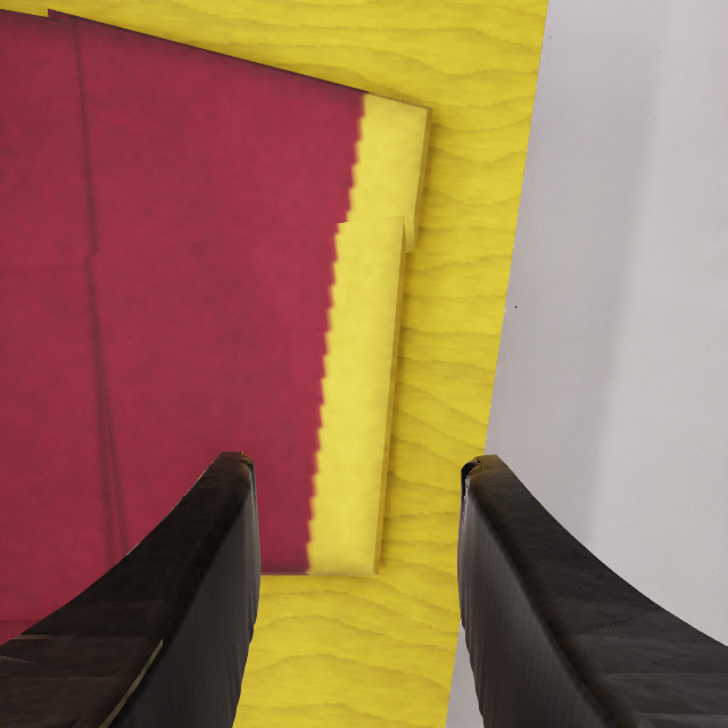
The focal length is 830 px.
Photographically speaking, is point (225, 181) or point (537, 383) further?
point (537, 383)

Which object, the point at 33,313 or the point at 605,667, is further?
the point at 33,313

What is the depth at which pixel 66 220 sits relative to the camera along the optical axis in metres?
0.172

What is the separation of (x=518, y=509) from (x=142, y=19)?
13.3 centimetres

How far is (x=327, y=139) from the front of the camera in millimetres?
170

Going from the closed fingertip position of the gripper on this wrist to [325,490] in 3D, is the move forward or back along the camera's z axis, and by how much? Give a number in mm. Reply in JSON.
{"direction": "forward", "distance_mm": 46}

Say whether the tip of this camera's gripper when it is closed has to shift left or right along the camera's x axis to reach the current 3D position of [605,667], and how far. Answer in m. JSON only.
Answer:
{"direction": "right", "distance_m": 0.021}

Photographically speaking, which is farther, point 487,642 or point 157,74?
point 157,74

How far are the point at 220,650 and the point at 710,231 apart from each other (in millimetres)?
211

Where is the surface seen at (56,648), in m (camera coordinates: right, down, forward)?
(-0.028, 0.025, 0.074)

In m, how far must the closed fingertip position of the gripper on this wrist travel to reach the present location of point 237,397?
0.054

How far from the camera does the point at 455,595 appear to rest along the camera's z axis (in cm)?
17.6

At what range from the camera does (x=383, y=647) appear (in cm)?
17.7

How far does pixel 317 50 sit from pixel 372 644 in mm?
126

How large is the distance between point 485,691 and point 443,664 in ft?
0.244

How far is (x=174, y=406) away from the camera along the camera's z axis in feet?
0.565

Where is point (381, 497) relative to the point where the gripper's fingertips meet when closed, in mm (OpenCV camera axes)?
(5, 7, 47)

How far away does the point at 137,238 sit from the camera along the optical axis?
0.172 meters

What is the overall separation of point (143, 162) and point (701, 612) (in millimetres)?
209

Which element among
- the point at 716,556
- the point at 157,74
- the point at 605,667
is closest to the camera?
the point at 605,667

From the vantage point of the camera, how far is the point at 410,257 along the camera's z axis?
6.87 inches

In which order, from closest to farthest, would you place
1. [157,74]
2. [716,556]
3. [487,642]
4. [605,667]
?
[605,667] → [487,642] → [157,74] → [716,556]

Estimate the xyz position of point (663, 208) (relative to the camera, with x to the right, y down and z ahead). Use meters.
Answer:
(0.092, -0.047, 0.254)

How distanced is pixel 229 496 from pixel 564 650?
1.92 inches

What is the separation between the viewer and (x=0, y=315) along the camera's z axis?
6.81 inches

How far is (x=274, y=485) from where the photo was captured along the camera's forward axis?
0.172 metres

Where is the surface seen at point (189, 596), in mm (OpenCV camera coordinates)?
(-18, 24, 86)
